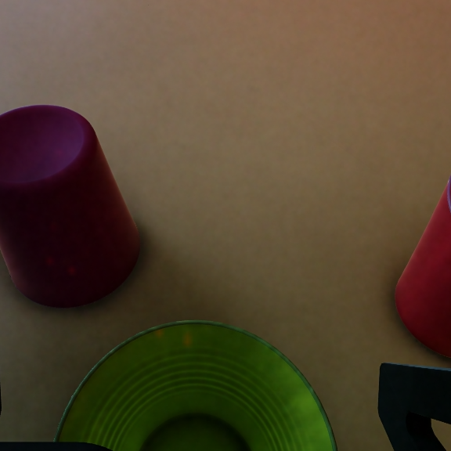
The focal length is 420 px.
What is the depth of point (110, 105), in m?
0.326
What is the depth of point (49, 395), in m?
0.202
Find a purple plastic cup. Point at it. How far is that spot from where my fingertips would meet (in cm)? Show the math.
Where the fingertips would meet: at (189, 387), depth ~ 11.1 cm
Purple plastic cup: at (42, 173), depth ~ 17.1 cm
Ahead = object depth - fingertip depth = 17.1 - 11.1 = 6.0 cm
Right of the fingertips ~ -6.1 cm
Down from the fingertips ~ -6.4 cm
Straight-line distance = sqrt(ahead**2 + right**2 + down**2) = sqrt(6.0**2 + (-6.1)**2 + (-6.4)**2) = 10.7 cm
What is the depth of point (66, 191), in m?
0.173
